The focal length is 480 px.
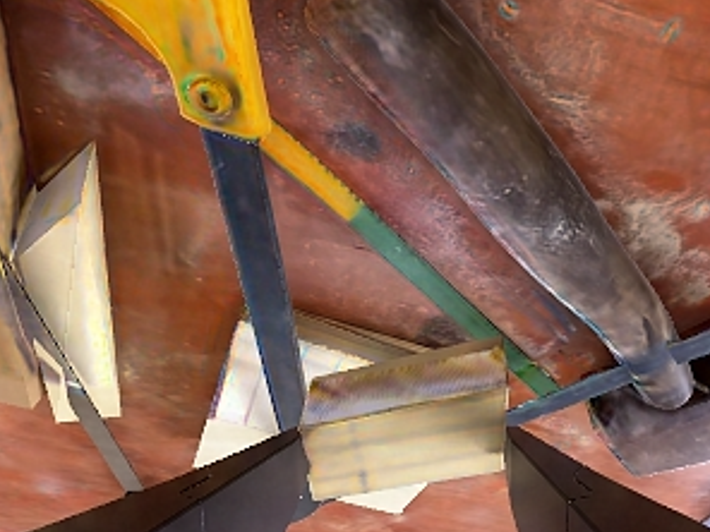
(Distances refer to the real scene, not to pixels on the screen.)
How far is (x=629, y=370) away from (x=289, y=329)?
5.56 inches

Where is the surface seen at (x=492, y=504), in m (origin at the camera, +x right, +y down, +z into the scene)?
(0.095, 0.155, 0.327)

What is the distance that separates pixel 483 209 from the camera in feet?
0.502

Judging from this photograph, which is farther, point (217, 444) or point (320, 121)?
point (217, 444)

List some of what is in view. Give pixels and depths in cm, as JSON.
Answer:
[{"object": "brown hammer", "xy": [396, 17], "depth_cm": 12.0}, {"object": "pale wood offcut", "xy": [387, 444], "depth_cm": 13.7}, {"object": "green yellow saw blade", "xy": [377, 236], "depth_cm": 20.7}]

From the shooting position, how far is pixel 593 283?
0.528 feet

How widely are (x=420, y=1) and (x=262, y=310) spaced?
12.6 centimetres

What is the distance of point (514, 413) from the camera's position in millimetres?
226

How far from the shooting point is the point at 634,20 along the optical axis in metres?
0.138

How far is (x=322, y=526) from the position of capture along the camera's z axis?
0.365m

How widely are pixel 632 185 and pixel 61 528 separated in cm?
19.2

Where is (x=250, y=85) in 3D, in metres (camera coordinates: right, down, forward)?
(-0.027, -0.051, 0.134)

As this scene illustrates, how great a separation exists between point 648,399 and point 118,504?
198mm

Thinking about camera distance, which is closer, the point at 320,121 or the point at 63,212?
the point at 320,121

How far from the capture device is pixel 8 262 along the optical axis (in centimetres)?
22.3

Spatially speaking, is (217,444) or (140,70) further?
(217,444)

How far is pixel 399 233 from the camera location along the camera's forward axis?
0.683 feet

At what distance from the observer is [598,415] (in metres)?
0.219
